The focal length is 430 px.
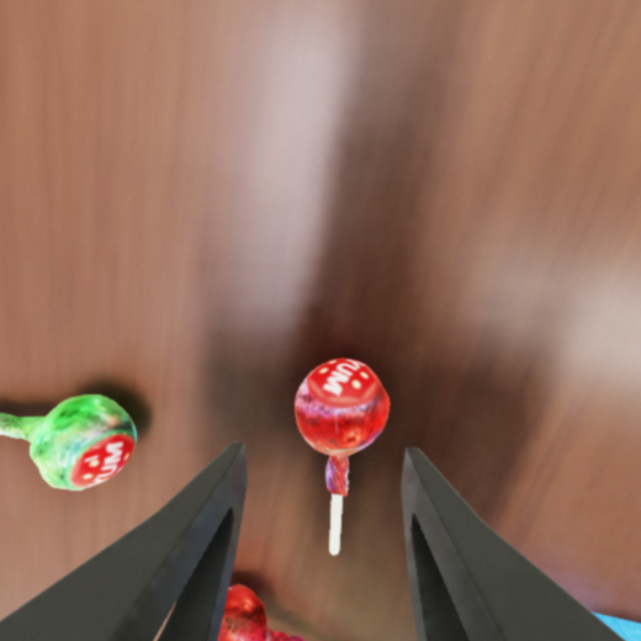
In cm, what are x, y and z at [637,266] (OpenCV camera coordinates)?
(8.8, -1.5, 11.4)

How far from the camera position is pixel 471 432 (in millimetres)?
137

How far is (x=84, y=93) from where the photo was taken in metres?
0.10

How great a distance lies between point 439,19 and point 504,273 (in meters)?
0.07

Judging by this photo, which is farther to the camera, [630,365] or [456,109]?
[630,365]

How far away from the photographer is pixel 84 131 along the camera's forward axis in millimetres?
109

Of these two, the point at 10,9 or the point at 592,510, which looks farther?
the point at 592,510

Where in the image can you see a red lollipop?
[347,388]

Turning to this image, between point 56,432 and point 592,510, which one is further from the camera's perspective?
point 592,510

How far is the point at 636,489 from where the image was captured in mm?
142

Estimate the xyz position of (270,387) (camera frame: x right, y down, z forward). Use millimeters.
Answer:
(-15, 21, 134)

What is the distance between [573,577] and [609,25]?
0.18 metres

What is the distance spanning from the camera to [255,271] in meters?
0.12

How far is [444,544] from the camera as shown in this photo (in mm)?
72

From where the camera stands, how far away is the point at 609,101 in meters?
0.10

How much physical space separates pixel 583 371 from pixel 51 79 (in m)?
0.16

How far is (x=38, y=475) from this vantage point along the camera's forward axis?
151mm

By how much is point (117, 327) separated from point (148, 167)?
4.8 centimetres

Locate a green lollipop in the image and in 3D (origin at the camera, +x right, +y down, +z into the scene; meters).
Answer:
(95, 423), at (-0.061, 0.028, 0.120)
